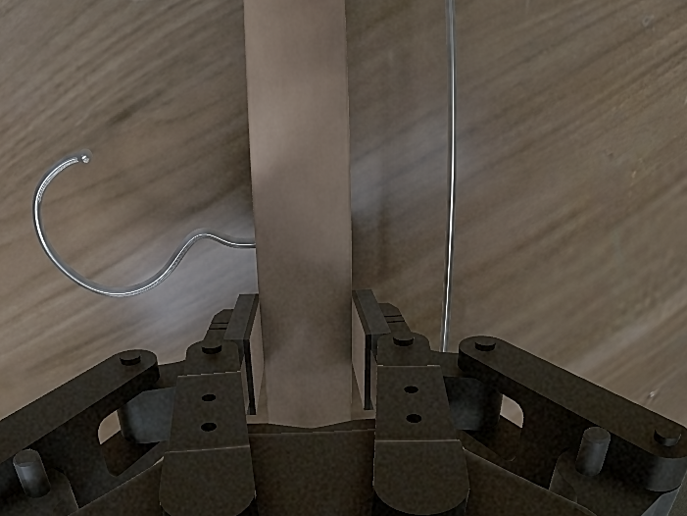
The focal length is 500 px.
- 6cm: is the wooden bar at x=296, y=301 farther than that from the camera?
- Yes
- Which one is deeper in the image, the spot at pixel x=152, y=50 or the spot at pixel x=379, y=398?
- The spot at pixel x=152, y=50
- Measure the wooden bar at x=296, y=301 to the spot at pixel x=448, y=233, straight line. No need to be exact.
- 5cm
